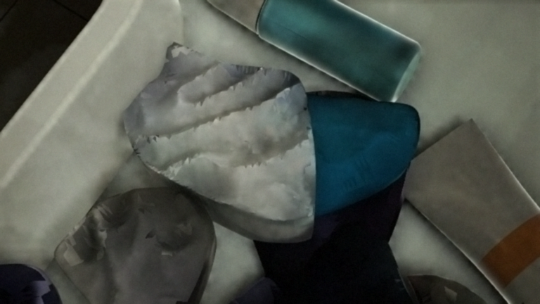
Of the two, pixel 100,76 and pixel 194,22, the one nearest the camera is pixel 100,76.
distance from the pale grey cloth at pixel 244,170 to pixel 194,22 is roughly 103 millimetres
The distance between the lens and the dark cloth at pixel 288,256 is 343 millimetres.
Measured from the camera, the farther of the pale grey cloth at pixel 244,170 and pixel 329,93 is pixel 329,93.
